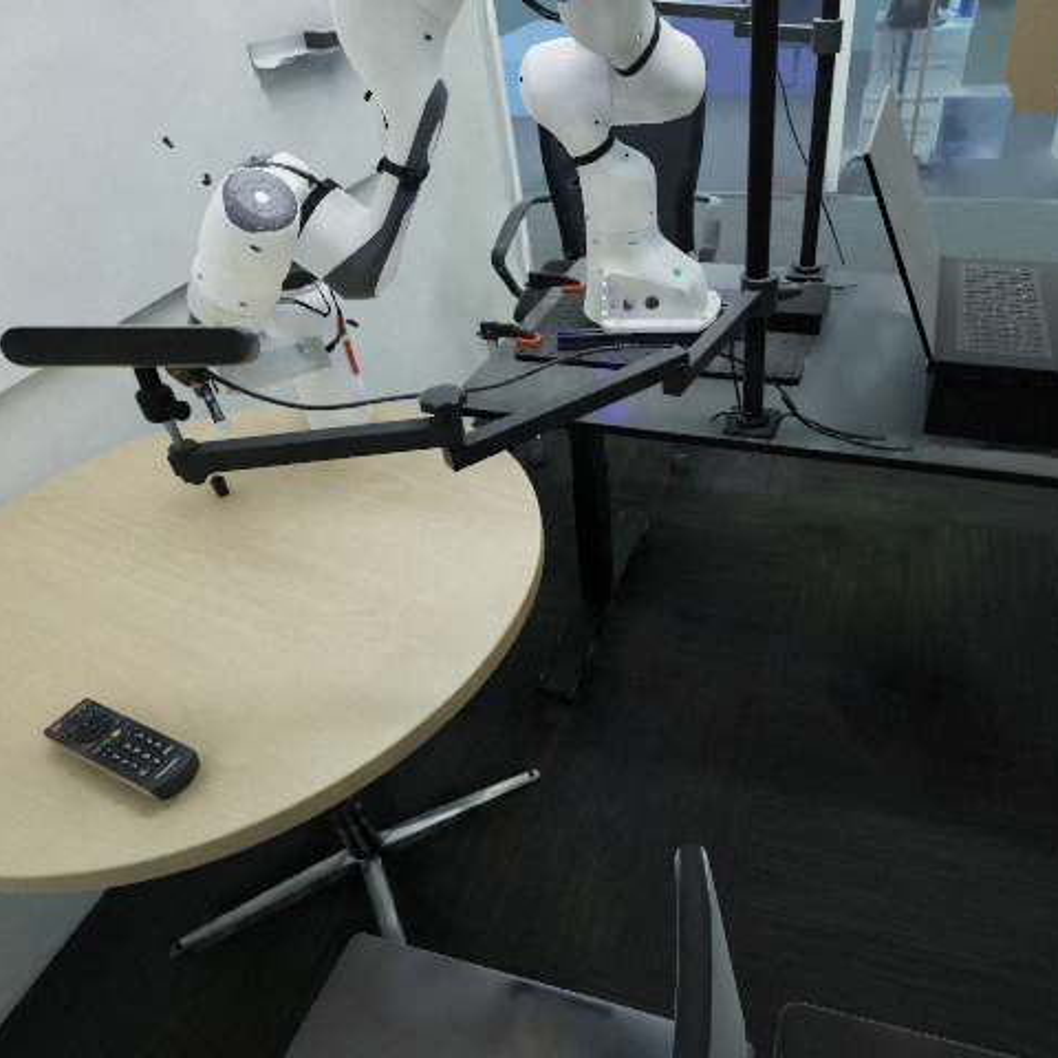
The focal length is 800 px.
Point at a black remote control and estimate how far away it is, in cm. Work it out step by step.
Location: (122, 735)
Opposite edges: (110, 773), (136, 720)
Span in pixels = √((136 - 110)² + (773 - 720)²) = 59 px
Physical span ≈ 5.3 cm
Distance from the camera = focal length · physical span / span in pixels = 800 · 5.3 / 59 = 71.9 cm
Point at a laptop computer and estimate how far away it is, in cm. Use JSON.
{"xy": [1028, 311], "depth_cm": 106.0}
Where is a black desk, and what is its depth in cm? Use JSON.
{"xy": [805, 340], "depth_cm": 125.4}
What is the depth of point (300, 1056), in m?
0.792
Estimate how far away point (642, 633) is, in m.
1.757
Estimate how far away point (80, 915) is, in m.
1.327
